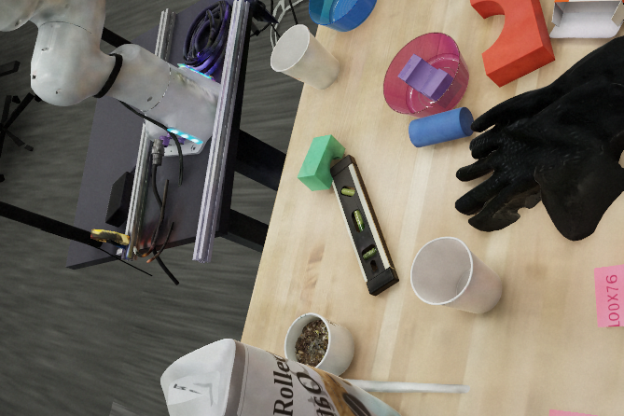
Prompt: how long is the white cup near [316, 70] actually, not in the image
Answer in mm.
Response: Approx. 108 mm

Prompt: How wide is the black torpedo level, so I know how far to open the claw in mm?
Response: Approx. 45 mm

Prompt: Determine whether the black torpedo level or the black glove is closer to the camera.
Response: The black glove

Prompt: Tell me which of the white cup near [316, 70] and the red block near [518, 43] sits nearer to the lens.
Response: The red block

